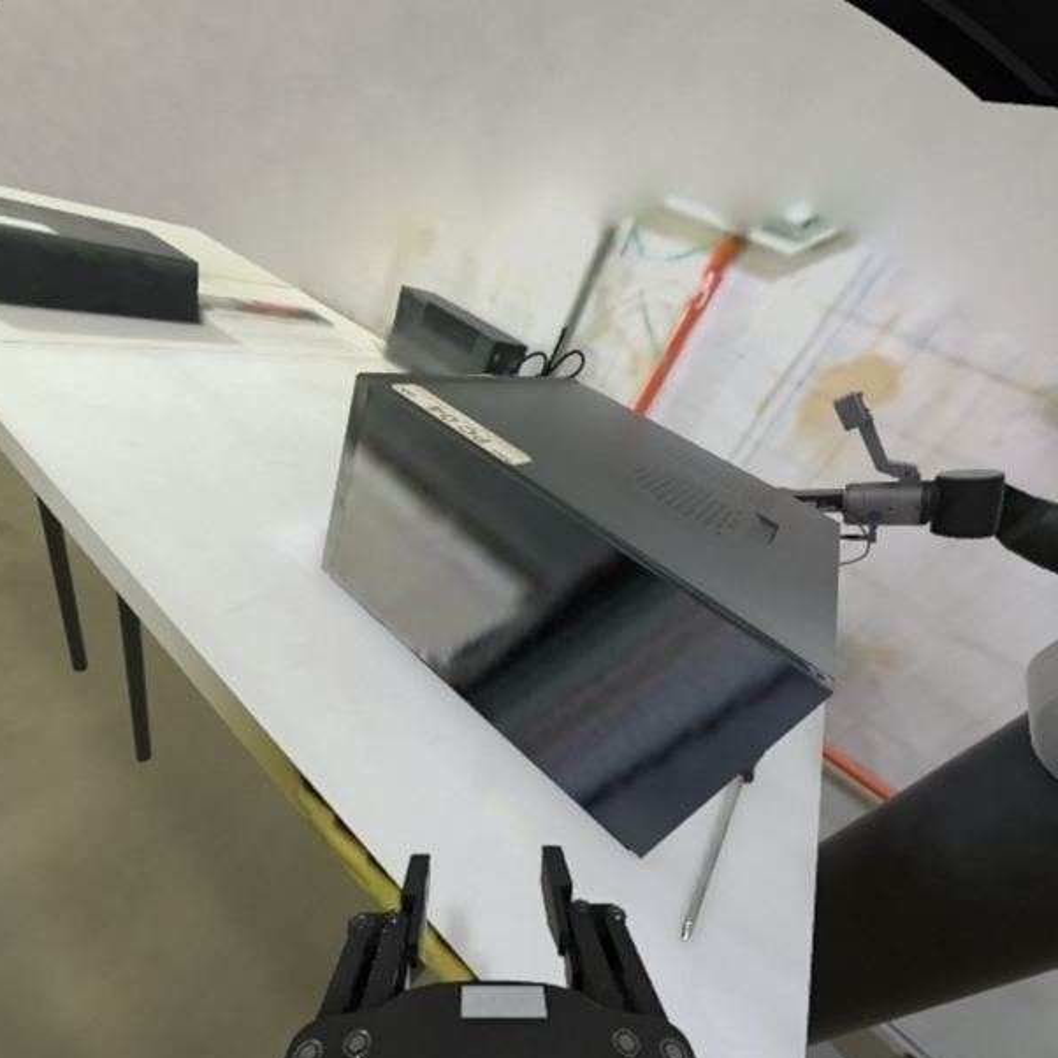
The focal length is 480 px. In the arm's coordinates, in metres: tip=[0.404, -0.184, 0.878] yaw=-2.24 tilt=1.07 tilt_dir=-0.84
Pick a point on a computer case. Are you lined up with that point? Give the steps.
Computer case: at (682, 673)
Spot straight below the gripper: below the image
Offset right in the image ≈ 0.101 m
Offset up in the image ≈ 0.094 m
Image right, in the arm's axes = (cos(yaw), sin(yaw)) = (cos(-2.24), sin(-2.24)) = (-0.620, -0.784)
Image up, in the arm's axes = (-sin(yaw), cos(yaw)) = (0.784, -0.620)
Move = offset right × image right + offset up × image up = 0.101 × (-0.620, -0.784) + 0.094 × (0.784, -0.620) = (0.011, -0.137) m
Target = tip + move = (0.404, -0.184) + (0.011, -0.137) = (0.415, -0.321) m
Distance to move = √(0.011² + (-0.137)²) = 0.137 m
Lined up (within 0.02 m)? 0.137 ≥ 0.02, so no
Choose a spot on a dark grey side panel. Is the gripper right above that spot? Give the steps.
Dark grey side panel: at (746, 519)
Spot straight below the gripper: below the image
Offset right in the image ≈ 0.194 m
Offset up in the image ≈ 0.245 m
Image right, in the arm's axes = (cos(yaw), sin(yaw)) = (cos(-2.24), sin(-2.24)) = (-0.620, -0.784)
Image up, in the arm's axes = (-sin(yaw), cos(yaw)) = (0.784, -0.620)
Move = offset right × image right + offset up × image up = 0.194 × (-0.620, -0.784) + 0.245 × (0.784, -0.620) = (0.072, -0.304) m
Target = tip + move = (0.404, -0.184) + (0.072, -0.304) = (0.476, -0.488) m
Distance to move = √(0.072² + (-0.304)²) = 0.312 m
Lined up (within 0.02 m)? 0.312 ≥ 0.02, so no
